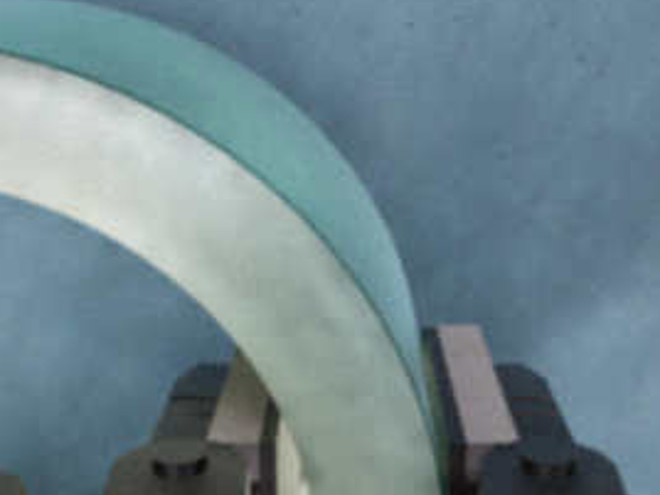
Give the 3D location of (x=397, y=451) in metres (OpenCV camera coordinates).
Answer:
(0.006, 0.019, 0.110)

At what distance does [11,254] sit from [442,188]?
0.202 ft

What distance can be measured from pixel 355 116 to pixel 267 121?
0.042m

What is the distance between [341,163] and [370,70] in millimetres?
26

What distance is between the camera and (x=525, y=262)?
17.1cm

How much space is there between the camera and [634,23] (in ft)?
0.532

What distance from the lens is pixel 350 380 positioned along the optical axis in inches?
4.26

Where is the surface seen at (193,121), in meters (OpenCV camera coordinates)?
(-0.012, -0.011, 0.105)

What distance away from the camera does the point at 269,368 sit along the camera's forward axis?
10.8 centimetres

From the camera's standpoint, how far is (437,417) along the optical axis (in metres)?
0.127

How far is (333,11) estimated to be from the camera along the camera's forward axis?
0.532 feet

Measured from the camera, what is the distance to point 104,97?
4.00 inches

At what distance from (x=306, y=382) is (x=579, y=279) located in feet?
0.244

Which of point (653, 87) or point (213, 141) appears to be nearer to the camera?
point (213, 141)

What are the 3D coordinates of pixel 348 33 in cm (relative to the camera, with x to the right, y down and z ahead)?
(0.3, -2.9, 16.3)

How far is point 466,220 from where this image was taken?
170 millimetres

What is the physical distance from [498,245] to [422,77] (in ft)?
0.086

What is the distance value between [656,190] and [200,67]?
0.072 meters

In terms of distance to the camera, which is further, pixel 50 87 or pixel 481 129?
pixel 481 129

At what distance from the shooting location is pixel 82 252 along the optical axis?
0.172 metres

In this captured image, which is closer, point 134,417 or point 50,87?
point 50,87
